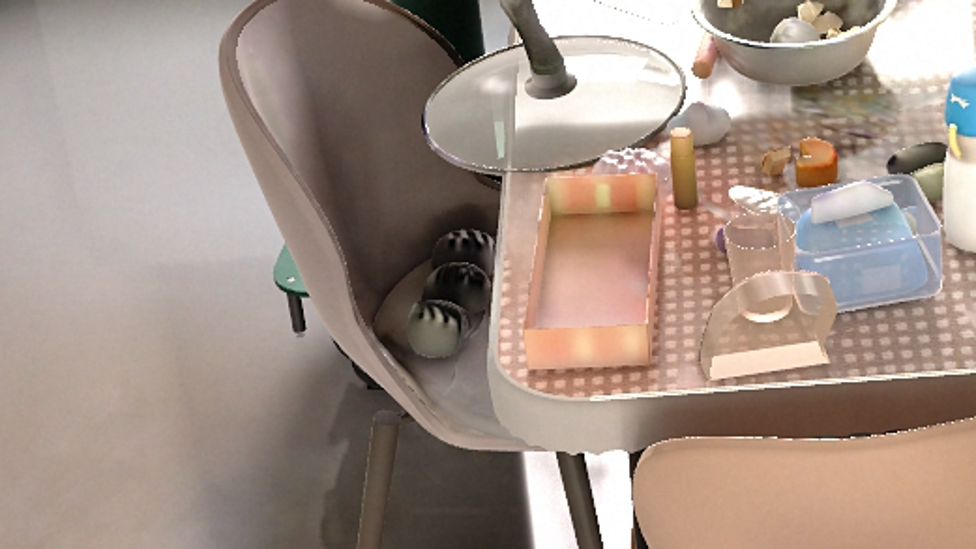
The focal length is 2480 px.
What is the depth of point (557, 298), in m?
2.65
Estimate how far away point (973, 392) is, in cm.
249.2
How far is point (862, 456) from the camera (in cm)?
222.4
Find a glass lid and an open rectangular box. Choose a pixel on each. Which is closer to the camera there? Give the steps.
Glass lid: at (508, 103), depth ~ 299.9 cm
Open rectangular box: at (615, 302), depth ~ 263.5 cm
Comparison: 263.5 < 299.9
Closer: open rectangular box
